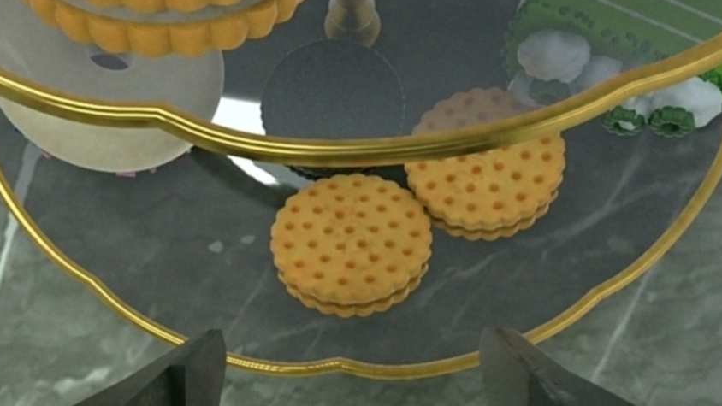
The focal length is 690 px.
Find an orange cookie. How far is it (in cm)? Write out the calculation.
Pixel: (340, 242)
Edge pixels: (271, 249), (431, 241)
Span in pixels = sqrt((431 - 271)**2 + (249 - 241)**2) = 160 px
Physical span ~ 4.7 cm
Distance from the camera = focal length * physical span / span in pixels = 690 * 4.7 / 160 = 20.3 cm
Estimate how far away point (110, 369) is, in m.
0.223
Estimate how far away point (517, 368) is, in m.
0.120
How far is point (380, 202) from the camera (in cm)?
20.7
